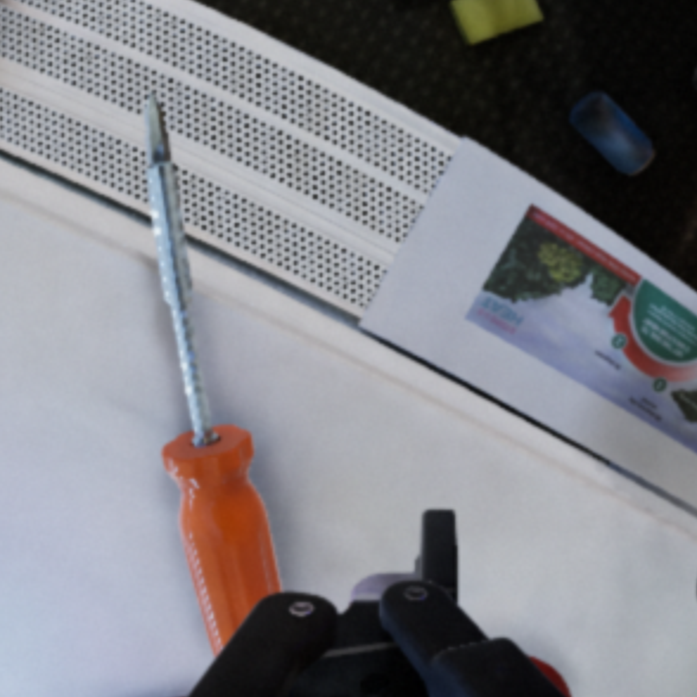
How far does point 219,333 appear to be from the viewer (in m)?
0.237

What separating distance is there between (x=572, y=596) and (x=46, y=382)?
0.215 metres

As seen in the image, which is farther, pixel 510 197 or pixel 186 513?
pixel 510 197

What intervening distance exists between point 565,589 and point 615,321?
0.204 meters

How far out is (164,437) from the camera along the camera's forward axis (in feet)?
0.796

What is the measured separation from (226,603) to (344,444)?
0.067 meters

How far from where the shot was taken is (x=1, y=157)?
1.222 feet

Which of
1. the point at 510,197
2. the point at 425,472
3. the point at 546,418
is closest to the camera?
the point at 425,472

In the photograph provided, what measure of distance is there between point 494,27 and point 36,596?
0.921 m

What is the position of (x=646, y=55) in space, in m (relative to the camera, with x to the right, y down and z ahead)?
(0.422, -0.451, 0.981)

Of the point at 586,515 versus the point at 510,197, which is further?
the point at 510,197

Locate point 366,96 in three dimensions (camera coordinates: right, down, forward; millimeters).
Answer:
(7, -136, 383)

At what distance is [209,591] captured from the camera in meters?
0.227

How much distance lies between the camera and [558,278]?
416 mm

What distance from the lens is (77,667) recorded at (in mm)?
260

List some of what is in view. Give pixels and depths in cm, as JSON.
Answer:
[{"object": "orange screwdriver", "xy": [214, 468], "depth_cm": 21.6}, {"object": "yellow sponge", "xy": [508, 8], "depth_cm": 93.2}]

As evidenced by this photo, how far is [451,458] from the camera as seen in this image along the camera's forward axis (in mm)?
255

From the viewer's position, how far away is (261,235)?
0.399 m
